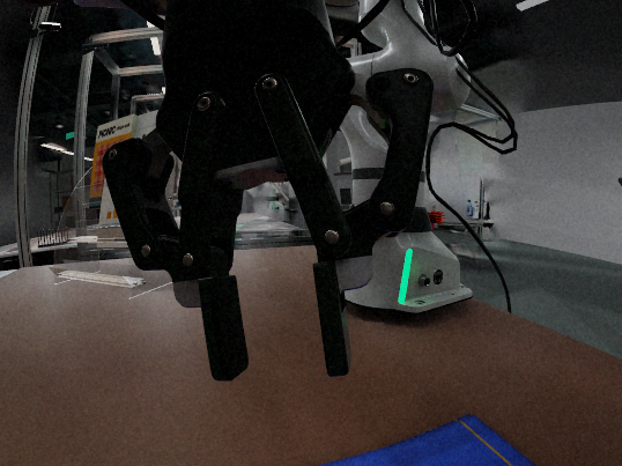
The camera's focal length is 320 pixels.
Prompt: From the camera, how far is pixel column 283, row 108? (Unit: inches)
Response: Maybe 4.0 inches.

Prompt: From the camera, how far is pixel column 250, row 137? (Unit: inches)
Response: Maybe 4.3 inches.

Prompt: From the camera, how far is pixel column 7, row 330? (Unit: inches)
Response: Maybe 13.4 inches.

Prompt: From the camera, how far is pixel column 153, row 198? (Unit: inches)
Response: Maybe 5.3 inches.

